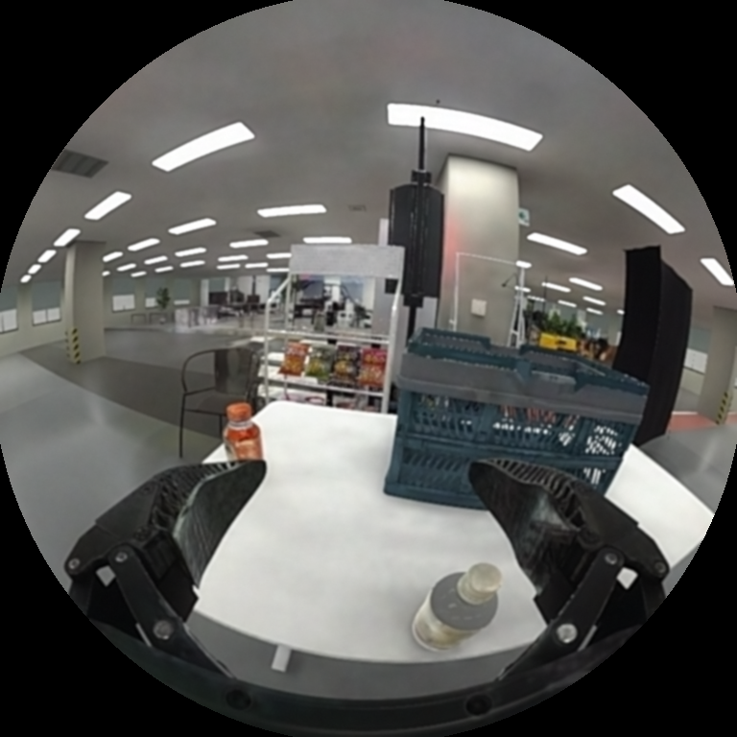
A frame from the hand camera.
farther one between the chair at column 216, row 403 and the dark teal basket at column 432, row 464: chair
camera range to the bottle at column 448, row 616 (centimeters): 12.8
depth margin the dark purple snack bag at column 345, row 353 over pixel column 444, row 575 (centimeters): 126.7
